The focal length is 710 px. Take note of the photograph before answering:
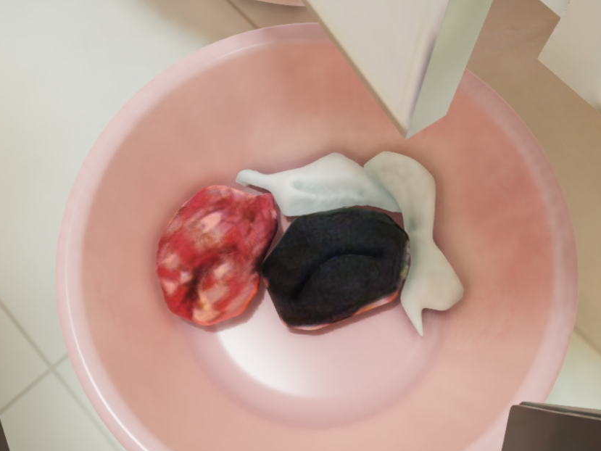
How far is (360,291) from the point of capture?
0.49 metres

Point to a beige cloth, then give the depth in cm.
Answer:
(437, 276), 49.7 cm

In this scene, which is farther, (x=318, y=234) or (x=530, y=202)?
(x=318, y=234)

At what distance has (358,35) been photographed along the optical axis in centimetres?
22.1

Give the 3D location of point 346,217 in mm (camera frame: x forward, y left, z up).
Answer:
(512, -33, 6)

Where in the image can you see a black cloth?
(328,285)

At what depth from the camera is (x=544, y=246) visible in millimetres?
432

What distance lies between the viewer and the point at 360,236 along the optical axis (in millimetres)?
499

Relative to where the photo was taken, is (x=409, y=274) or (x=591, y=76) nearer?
(x=591, y=76)

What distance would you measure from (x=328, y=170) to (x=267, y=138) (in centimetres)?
5.2

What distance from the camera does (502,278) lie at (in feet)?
1.53

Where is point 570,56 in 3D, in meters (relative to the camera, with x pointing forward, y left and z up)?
(0.227, -0.087, 0.054)

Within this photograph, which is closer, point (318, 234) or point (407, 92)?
point (407, 92)

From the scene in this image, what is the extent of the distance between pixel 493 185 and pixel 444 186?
0.155 feet

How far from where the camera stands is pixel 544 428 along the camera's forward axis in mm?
87

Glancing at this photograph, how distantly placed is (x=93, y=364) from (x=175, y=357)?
0.289 ft

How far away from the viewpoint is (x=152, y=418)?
410mm

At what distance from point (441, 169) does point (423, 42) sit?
33.1cm

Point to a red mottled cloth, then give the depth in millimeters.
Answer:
(199, 286), 487 millimeters

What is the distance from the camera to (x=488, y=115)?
0.45 m
